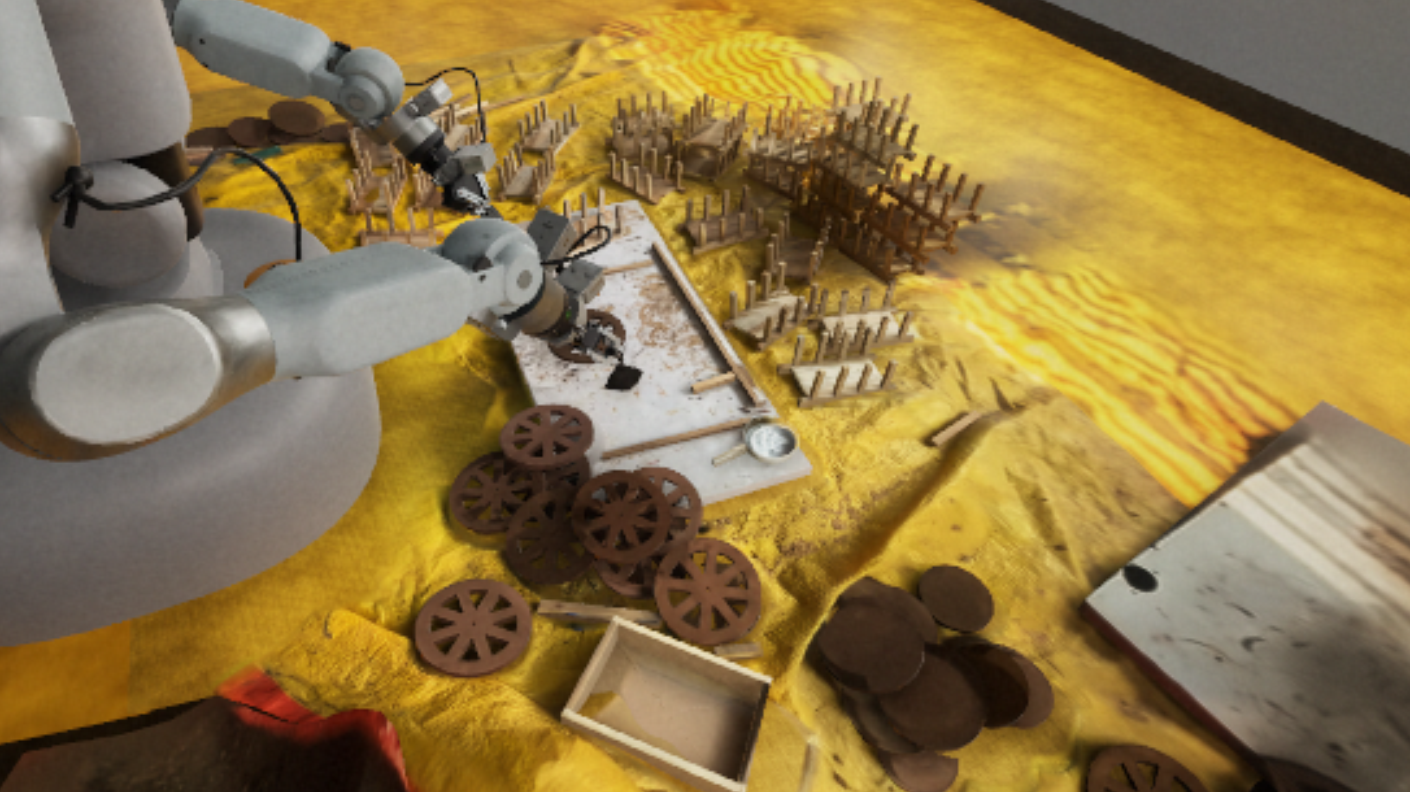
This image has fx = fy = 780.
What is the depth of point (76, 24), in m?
0.648
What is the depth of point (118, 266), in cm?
75.7
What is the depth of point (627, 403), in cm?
118.0
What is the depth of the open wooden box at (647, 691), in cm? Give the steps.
Actual size ≈ 19.3 cm
Edge pixels: (589, 663), (755, 743)
Apparent size = √((755 − 589)² + (743 − 663)²) = 184 px
Depth = focal length × actual size ÷ apparent size = 780 × 19.3 ÷ 184 = 81.8 cm
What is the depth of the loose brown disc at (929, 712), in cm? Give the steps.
Actual size ≈ 11.6 cm
Edge pixels: (906, 739), (973, 665)
Apparent size = √((973 − 906)² + (739 − 665)²) = 100 px
Depth = focal length × actual size ÷ apparent size = 780 × 11.6 ÷ 100 = 90.5 cm
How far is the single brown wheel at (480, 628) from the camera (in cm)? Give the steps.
Actual size ≈ 13.1 cm
Edge pixels: (416, 628), (531, 628)
Apparent size = 531 − 416 = 115 px
Depth = focal length × actual size ÷ apparent size = 780 × 13.1 ÷ 115 = 88.9 cm
